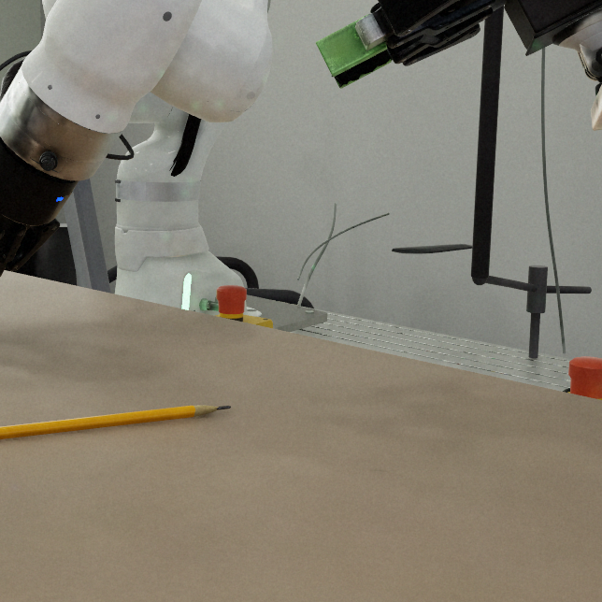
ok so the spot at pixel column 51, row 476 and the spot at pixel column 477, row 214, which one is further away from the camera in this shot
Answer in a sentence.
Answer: It would be the spot at pixel column 477, row 214.
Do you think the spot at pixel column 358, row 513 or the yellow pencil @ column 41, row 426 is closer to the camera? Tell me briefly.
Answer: The spot at pixel column 358, row 513.
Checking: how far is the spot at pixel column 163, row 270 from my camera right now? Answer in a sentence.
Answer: It's 139.0 centimetres away.
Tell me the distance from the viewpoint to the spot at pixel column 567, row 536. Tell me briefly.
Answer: Estimated at 50.1 centimetres.
